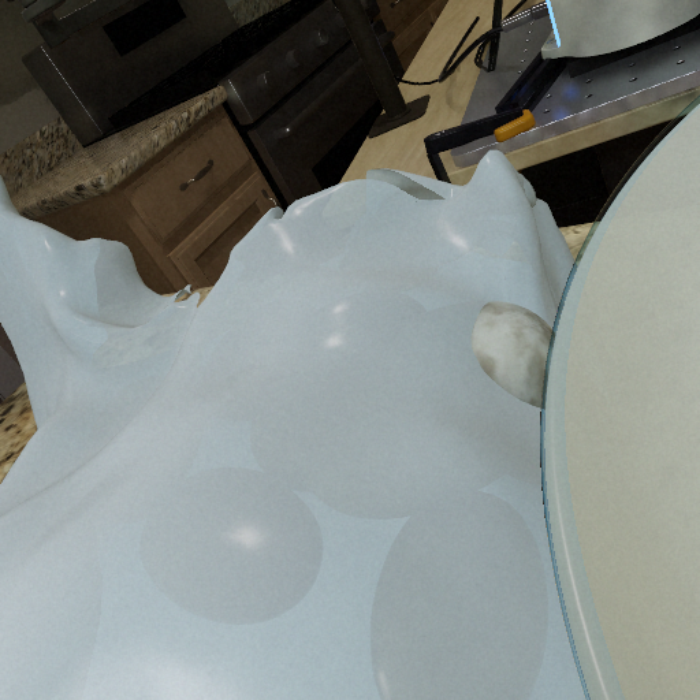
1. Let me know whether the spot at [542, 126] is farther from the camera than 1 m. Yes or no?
No
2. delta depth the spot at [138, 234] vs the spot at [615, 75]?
0.80 m
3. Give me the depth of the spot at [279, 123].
1.70 m
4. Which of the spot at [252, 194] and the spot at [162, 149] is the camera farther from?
The spot at [252, 194]
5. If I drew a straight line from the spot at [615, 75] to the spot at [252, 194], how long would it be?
1.16 m
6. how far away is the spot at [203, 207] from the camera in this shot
1.54 m
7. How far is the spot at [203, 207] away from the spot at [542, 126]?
1.08 m
